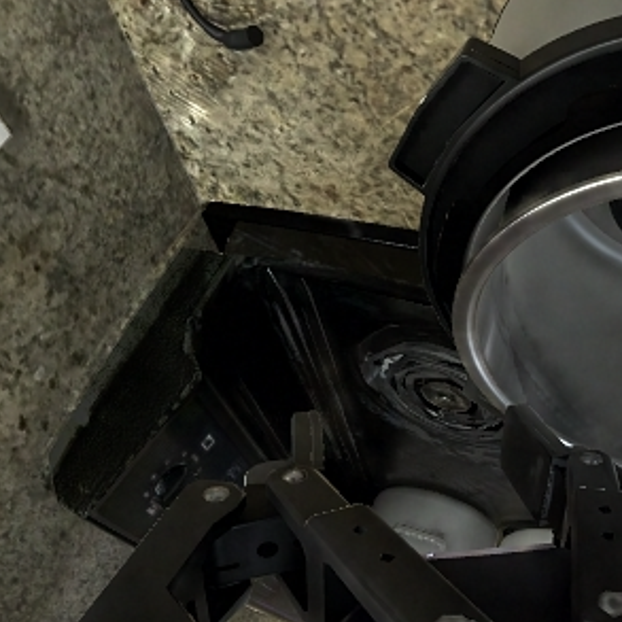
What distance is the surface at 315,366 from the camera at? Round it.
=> 26 in
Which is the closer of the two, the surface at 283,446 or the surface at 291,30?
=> the surface at 291,30
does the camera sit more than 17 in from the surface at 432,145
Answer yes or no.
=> no
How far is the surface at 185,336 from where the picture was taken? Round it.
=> 19 in
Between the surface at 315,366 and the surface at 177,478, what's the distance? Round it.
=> 10 in
